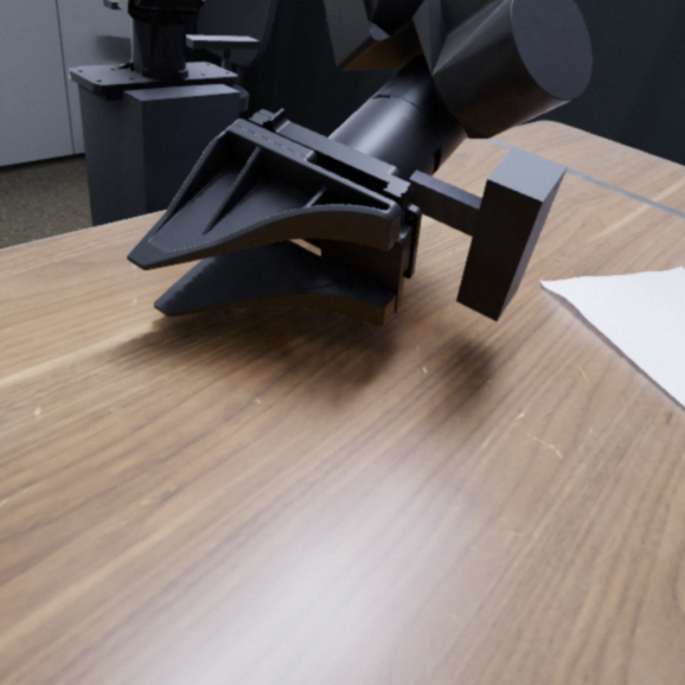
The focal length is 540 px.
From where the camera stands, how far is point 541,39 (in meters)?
0.240

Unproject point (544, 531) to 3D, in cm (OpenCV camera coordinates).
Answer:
(8.2, 7.7, 22.7)

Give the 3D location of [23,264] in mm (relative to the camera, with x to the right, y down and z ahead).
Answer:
(-183, -45, 305)

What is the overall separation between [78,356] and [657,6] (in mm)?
1928

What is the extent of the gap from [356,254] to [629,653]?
7.79 inches

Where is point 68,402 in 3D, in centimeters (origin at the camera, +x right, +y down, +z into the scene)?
(-11.9, 2.6, 23.3)

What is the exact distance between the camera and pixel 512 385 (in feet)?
0.980

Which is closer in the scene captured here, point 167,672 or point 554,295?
point 167,672

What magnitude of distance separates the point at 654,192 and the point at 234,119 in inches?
20.09

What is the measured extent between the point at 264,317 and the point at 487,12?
18.6 cm

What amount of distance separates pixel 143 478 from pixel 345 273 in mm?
145

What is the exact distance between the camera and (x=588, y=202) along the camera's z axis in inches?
21.99

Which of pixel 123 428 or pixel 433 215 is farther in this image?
pixel 433 215

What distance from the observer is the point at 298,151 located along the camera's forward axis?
247mm

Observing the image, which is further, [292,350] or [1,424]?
[292,350]

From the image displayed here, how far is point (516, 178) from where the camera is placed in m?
0.231

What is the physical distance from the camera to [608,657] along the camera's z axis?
0.192 metres

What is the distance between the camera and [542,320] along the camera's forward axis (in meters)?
0.358

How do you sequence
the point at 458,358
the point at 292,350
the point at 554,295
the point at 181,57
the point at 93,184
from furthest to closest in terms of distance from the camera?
the point at 93,184
the point at 181,57
the point at 554,295
the point at 458,358
the point at 292,350

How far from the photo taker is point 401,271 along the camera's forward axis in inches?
10.62

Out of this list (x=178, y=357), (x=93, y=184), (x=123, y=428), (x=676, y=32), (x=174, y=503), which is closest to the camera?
(x=174, y=503)

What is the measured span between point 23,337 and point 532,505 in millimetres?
248

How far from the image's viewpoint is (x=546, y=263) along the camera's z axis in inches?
16.81
